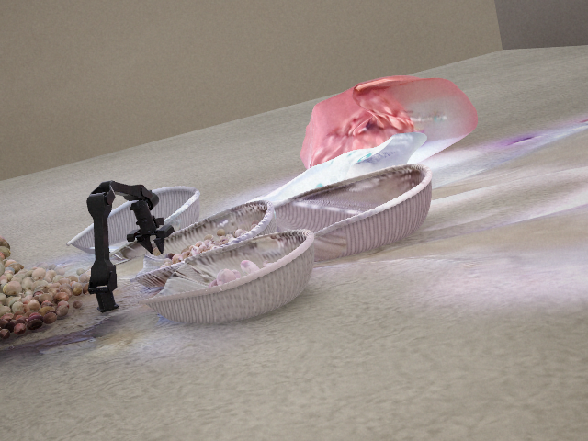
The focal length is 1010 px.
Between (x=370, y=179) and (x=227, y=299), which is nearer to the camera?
(x=227, y=299)

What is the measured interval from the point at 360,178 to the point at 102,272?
105.9cm

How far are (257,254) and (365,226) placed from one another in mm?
386

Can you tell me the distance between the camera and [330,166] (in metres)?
4.389

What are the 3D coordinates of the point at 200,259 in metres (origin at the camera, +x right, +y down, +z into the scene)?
(-0.324, 0.135, 3.490)

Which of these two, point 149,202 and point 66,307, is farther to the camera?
point 149,202

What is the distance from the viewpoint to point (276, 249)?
11.045 ft

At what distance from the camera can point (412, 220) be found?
353.0 cm

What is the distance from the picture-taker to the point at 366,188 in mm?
3870

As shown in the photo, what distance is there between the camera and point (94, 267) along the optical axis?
3.437 m

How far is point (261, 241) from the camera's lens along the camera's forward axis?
339.1 cm

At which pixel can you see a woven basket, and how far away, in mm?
(381, 211), 3472 mm

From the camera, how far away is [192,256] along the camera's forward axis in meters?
3.493

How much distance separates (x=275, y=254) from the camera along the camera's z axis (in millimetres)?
3370

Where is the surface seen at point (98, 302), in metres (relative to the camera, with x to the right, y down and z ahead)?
(-0.665, 0.280, 3.428)

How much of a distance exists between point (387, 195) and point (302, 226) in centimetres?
34.6

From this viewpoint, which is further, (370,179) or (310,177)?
(310,177)

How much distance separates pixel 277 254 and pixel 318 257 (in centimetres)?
20.1
